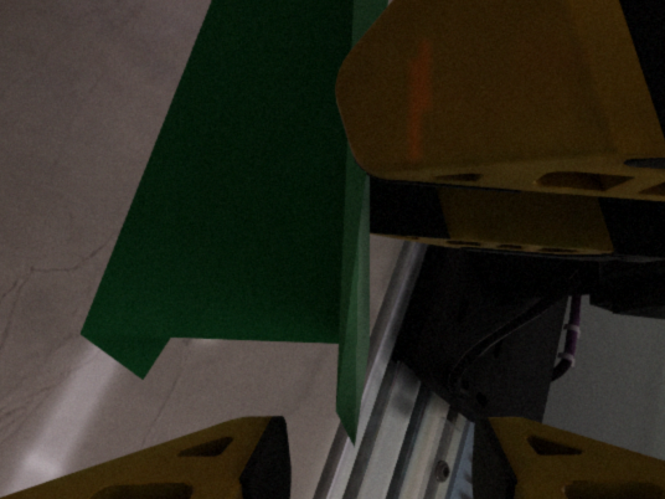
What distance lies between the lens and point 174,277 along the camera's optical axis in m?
0.14

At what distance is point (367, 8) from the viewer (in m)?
0.11

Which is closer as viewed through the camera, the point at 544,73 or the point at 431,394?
the point at 544,73

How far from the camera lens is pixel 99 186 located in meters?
0.28

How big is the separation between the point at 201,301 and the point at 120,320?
0.62 inches

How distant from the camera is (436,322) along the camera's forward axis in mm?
376

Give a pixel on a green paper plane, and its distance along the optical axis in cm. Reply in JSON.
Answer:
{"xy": [235, 242], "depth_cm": 14.8}

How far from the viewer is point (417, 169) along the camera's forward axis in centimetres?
8.7

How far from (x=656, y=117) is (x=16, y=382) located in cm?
23.1

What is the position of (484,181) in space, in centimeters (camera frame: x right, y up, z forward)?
(1.9, 0.9, 9.0)

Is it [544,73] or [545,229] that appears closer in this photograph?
[544,73]

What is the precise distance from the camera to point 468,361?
0.34 m

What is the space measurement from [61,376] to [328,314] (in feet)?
0.45

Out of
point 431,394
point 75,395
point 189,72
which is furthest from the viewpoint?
point 431,394

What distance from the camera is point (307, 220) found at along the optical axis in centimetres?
15.7

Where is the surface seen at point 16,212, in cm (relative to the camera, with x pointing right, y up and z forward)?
(-10.6, 1.2, 25.2)

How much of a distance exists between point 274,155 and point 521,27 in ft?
0.28

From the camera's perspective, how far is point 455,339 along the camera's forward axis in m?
0.38
